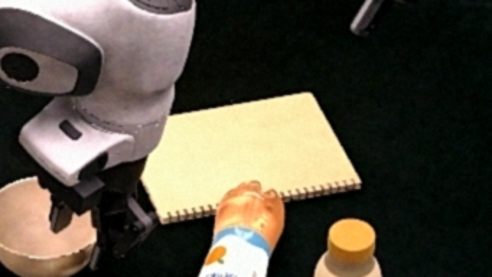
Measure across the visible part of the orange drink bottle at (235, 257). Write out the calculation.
Actual size ≈ 5.6 cm
Edges: (209, 250), (266, 266)
Size in pixels = √((266 − 209)² + (266 − 250)²) = 59 px
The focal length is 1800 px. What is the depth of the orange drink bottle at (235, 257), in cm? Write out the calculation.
Distance = focal length × actual size / size in pixels = 1800 × 5.6 / 59 = 170.8 cm
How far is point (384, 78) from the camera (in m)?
1.982
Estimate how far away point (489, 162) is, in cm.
187.9
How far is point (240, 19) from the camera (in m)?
2.059
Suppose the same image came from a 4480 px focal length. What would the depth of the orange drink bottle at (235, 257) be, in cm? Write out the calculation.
Distance = focal length × actual size / size in pixels = 4480 × 5.6 / 59 = 425.2 cm
